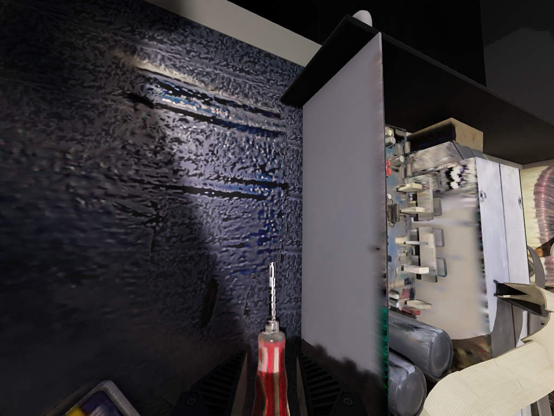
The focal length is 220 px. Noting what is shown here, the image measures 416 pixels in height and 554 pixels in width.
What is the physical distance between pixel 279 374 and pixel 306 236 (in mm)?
102

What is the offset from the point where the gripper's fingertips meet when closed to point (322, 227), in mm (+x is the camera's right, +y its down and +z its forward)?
(39, -100, 15)

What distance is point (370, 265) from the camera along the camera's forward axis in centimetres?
13.0

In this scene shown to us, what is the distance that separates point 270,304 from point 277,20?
0.711 metres

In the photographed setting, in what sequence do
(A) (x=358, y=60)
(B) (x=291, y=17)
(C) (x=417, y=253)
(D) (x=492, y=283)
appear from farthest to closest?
(B) (x=291, y=17), (C) (x=417, y=253), (D) (x=492, y=283), (A) (x=358, y=60)

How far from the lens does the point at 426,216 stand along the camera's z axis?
0.200 meters

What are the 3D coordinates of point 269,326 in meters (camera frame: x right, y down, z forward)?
(-0.006, 0.089, 0.169)

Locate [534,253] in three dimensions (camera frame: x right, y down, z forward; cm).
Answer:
(24.0, 4.2, 20.8)

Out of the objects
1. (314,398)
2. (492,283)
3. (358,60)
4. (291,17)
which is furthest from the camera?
(291,17)

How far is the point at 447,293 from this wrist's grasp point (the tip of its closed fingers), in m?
0.158

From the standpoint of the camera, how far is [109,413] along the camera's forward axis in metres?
0.122

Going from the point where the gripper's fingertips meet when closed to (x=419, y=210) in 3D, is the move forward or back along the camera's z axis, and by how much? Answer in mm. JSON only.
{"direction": "forward", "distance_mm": 37}

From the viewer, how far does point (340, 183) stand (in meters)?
0.157

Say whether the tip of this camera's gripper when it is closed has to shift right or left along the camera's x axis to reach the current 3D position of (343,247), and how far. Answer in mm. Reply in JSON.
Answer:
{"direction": "right", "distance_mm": 49}

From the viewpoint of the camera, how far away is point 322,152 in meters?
0.178

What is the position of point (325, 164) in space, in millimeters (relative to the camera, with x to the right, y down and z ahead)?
(38, -34, 173)

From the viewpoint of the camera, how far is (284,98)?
0.202 m

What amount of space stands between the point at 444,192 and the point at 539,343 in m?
0.114

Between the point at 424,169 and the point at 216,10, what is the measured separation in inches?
9.27

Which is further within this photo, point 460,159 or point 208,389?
point 460,159

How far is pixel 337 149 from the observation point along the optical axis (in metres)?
0.162

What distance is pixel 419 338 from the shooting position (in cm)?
14.4

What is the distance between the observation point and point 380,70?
0.427 feet

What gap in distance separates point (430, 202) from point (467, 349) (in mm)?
119

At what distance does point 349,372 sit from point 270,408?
0.062 metres

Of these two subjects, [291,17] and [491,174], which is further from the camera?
[291,17]

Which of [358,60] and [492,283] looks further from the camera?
[492,283]
